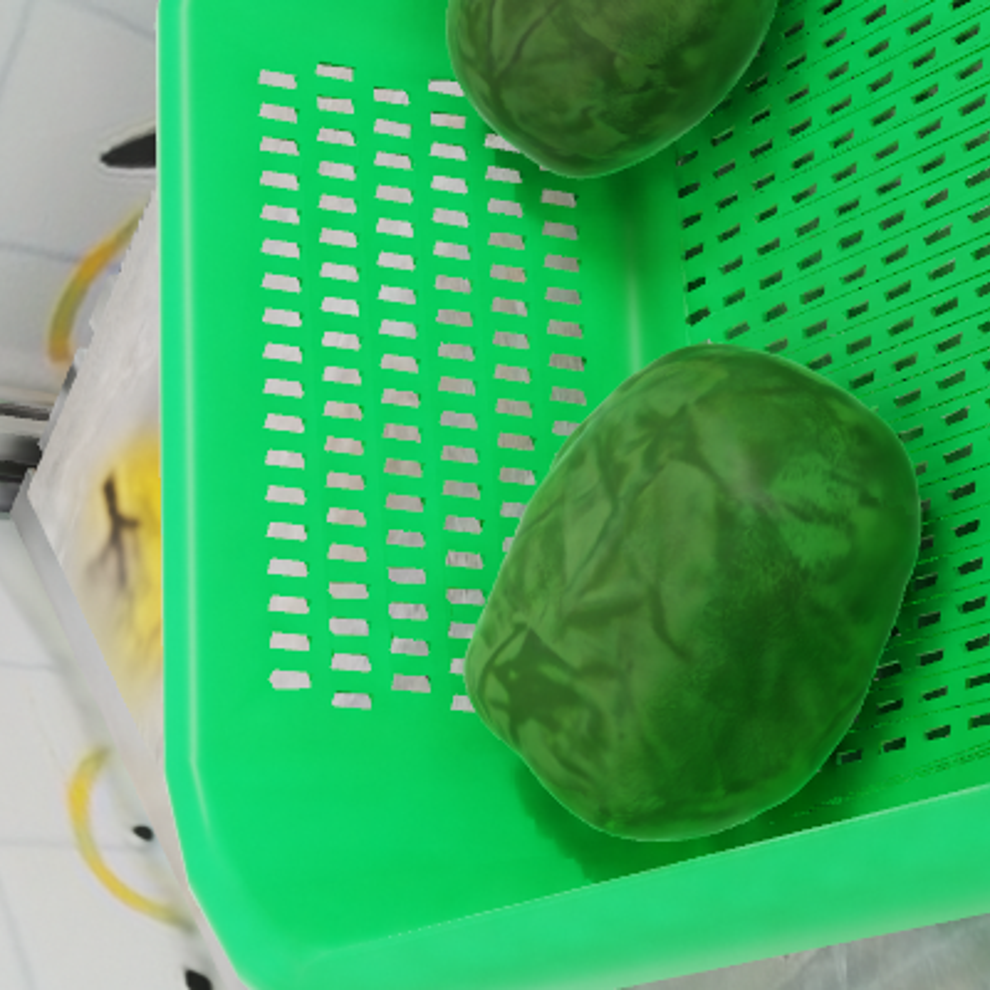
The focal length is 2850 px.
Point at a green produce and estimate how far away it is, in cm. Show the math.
Location: (726, 501)
Edges: (599, 831), (796, 361)
Size in the image = √((796 - 599)² + (831 - 361)²) = 510 px
Actual size ≈ 8.9 cm
Distance from the camera = focal length × actual size / size in the image = 2850 × 8.9 / 510 = 49.7 cm
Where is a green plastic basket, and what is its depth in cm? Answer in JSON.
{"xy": [382, 803], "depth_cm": 53.5}
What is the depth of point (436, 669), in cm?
55.2
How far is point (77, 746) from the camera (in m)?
0.82
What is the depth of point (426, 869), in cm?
52.4
